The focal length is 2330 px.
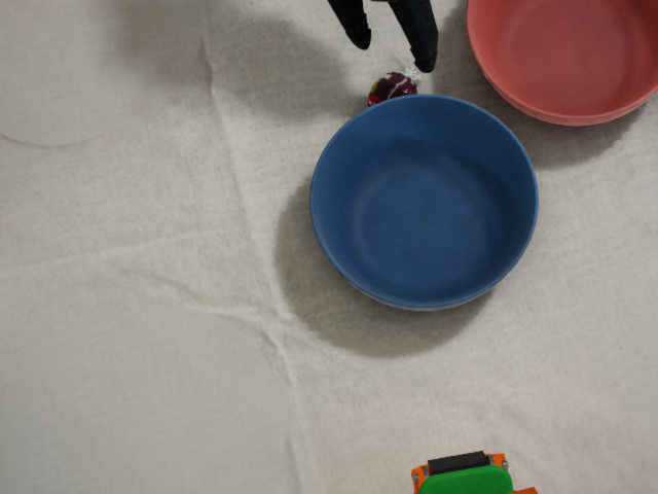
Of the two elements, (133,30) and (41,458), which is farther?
(133,30)

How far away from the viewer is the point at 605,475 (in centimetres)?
128.4

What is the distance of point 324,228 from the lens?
131.2cm

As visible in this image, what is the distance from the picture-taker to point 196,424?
1305mm

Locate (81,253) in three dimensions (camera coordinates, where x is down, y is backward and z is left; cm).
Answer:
(0.4, -134.3, 14.3)

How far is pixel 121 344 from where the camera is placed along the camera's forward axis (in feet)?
4.341

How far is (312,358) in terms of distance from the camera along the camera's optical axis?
51.78 inches

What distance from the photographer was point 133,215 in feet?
4.429

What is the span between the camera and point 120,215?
1350 mm

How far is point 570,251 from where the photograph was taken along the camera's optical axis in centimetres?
133.0

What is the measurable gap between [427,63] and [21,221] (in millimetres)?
254

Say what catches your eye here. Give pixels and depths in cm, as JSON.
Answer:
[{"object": "blue bowl", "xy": [470, 195], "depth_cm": 134.1}]

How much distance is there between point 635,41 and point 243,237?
25.8 cm

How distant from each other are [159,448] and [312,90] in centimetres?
23.2

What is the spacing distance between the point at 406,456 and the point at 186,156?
221 millimetres

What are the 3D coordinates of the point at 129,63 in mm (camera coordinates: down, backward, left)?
(-109, -1383, 119)
